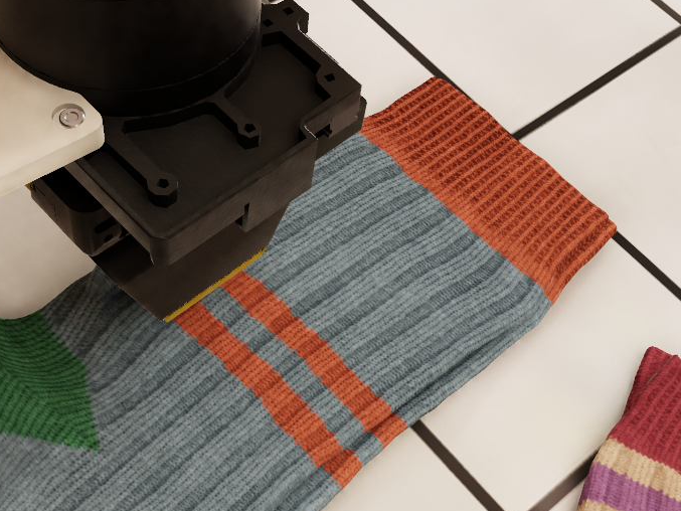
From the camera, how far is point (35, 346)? 31.0 centimetres
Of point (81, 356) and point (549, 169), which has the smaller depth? point (81, 356)
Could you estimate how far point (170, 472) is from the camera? 29.8 centimetres
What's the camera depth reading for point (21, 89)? 22.3 centimetres
